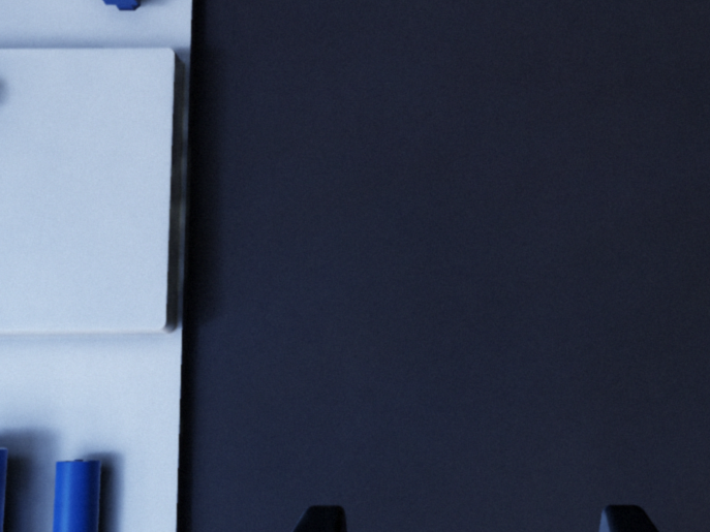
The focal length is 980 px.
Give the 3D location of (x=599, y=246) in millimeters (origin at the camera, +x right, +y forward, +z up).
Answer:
(94, 369, 8)

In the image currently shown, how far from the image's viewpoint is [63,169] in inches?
14.47

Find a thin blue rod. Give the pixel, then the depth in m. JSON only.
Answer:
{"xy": [79, 496], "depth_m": 0.346}

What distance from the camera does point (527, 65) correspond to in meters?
0.383

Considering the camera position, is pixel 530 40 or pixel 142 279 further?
pixel 530 40

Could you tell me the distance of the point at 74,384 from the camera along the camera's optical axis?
367 millimetres

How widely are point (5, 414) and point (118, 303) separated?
60 mm

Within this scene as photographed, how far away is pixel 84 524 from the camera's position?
0.345m

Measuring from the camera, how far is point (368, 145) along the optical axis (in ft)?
1.254

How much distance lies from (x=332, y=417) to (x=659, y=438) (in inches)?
4.80

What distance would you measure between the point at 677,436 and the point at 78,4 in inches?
11.14

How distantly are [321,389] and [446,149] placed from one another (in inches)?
4.10

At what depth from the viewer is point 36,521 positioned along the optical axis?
0.360 m

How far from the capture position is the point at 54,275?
36.1cm

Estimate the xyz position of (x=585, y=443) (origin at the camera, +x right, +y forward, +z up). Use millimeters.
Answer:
(85, 356, -66)

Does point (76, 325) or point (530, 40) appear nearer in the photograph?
point (76, 325)

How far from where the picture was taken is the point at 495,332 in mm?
366
